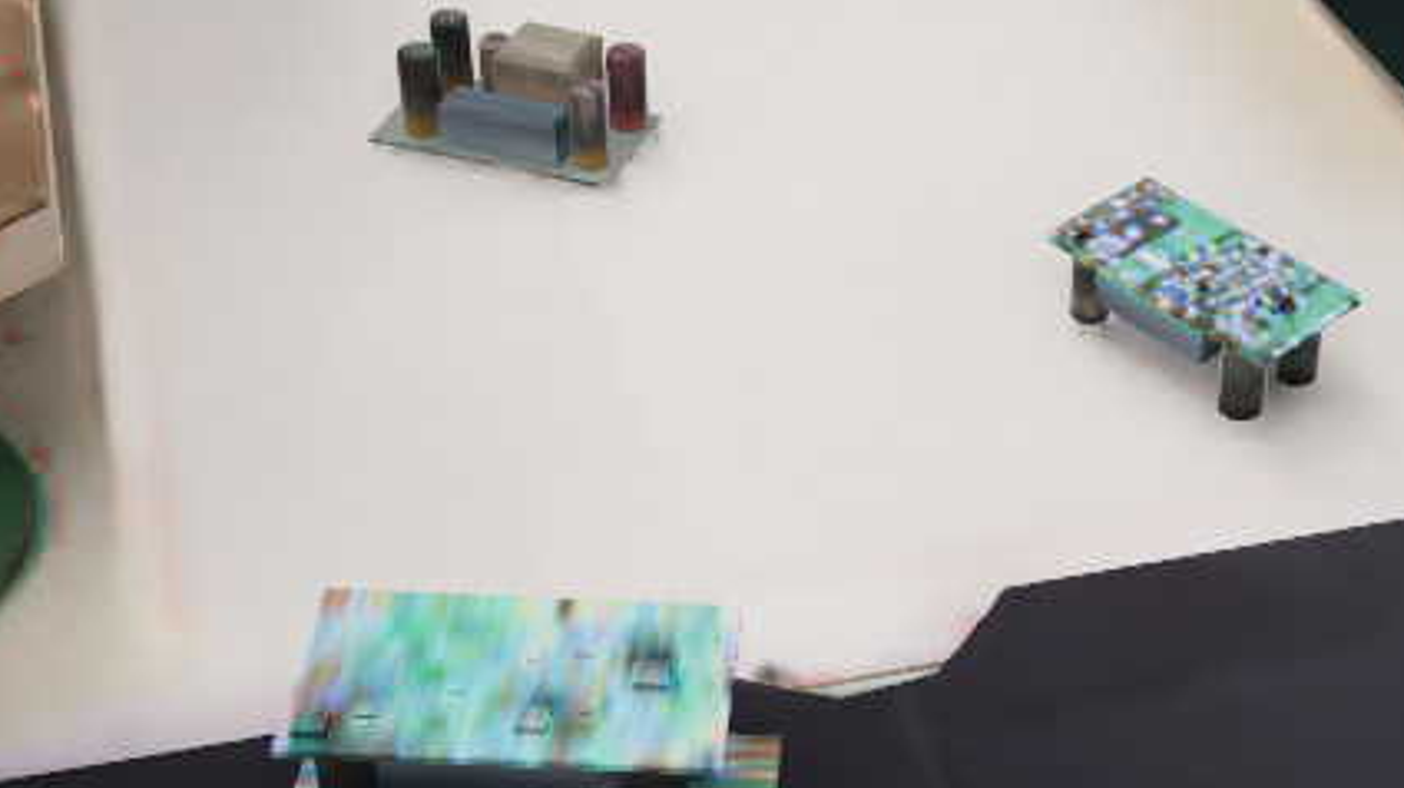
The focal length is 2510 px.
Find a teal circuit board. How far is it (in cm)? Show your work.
Position in the image: (630, 677)
Edges: (288, 694), (727, 716)
Size in the image = sqrt((727 - 288)^2 + (716 - 694)^2) = 440 px
True size ≈ 6.1 cm
Distance = focal length * true size / size in the image = 2510 * 6.1 / 440 = 34.8 cm
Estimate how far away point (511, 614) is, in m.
0.36
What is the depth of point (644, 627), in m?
0.36
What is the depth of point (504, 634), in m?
0.36
